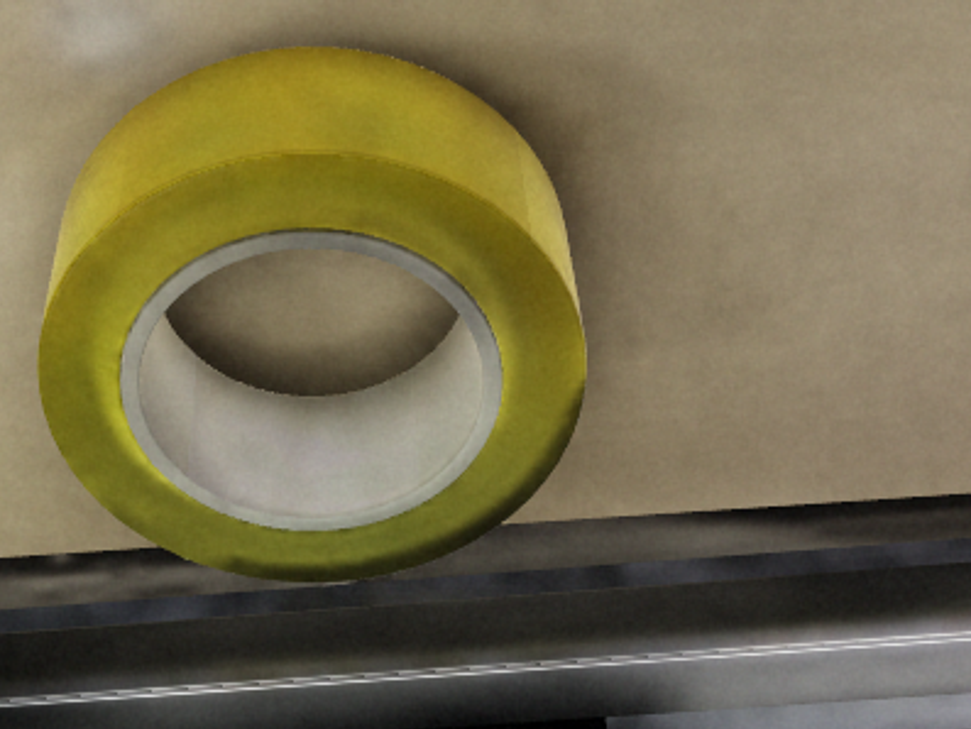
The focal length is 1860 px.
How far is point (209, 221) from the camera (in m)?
0.149
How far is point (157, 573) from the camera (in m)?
0.214
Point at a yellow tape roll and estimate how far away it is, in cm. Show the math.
Position in the image: (270, 130)
Endpoints: (44, 314), (579, 314)
Span in the image = 579 − 44 = 535 px
True span ≈ 4.5 cm
Distance from the camera = focal length × true span / span in the image = 1860 × 4.5 / 535 = 15.6 cm
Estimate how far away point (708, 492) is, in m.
0.190
